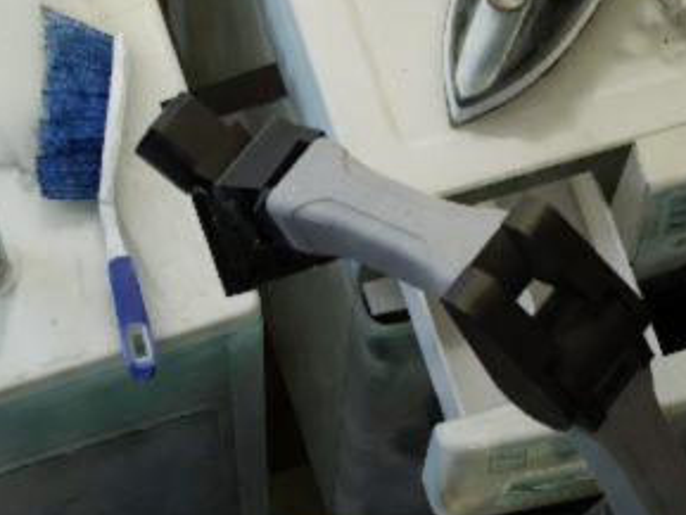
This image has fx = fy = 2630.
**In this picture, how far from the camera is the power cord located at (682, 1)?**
about 6.9 ft

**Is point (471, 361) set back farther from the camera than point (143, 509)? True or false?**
false

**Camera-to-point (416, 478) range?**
about 8.9 ft

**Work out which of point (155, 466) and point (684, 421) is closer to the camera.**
point (684, 421)

